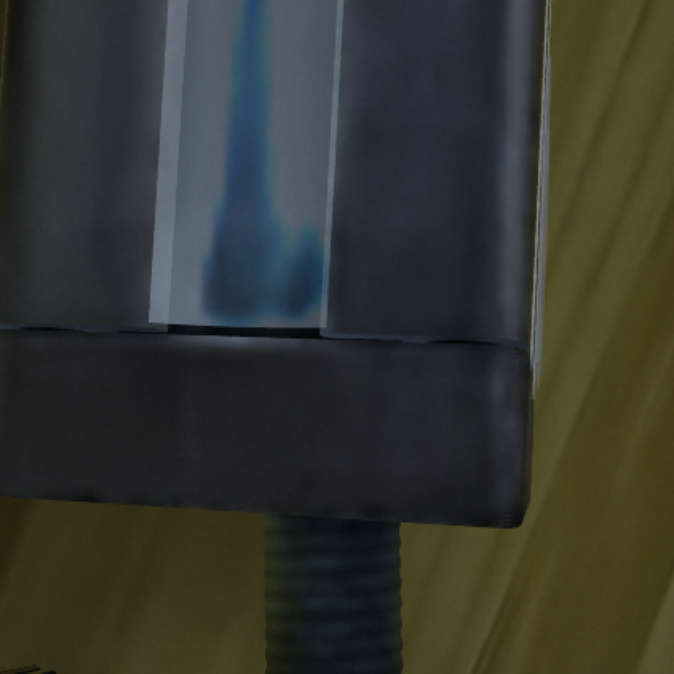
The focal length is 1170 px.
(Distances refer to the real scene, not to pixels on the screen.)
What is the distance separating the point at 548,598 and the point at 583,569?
0.033ft

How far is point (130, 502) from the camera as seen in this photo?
6.0 cm

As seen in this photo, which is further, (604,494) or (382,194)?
(604,494)

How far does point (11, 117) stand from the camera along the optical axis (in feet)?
0.208

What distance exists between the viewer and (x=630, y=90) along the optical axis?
9.75 inches

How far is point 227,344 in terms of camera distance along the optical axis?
0.197 feet

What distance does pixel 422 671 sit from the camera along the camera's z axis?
9.47 inches

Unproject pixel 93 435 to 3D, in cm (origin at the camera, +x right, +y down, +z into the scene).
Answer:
(-1.3, 0.5, 6.1)

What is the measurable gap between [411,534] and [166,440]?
18.2 cm

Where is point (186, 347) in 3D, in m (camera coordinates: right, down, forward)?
(-0.008, 0.001, 0.061)

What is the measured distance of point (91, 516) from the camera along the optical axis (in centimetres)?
21.2

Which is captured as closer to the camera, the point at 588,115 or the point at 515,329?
the point at 515,329

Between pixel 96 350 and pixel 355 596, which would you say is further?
pixel 355 596

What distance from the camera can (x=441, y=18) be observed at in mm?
60

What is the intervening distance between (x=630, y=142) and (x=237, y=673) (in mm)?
135

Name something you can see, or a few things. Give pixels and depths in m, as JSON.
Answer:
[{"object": "aluminium post", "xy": [186, 88], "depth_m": 0.062}]

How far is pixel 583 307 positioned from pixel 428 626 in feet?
0.242

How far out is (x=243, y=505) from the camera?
5.9 cm
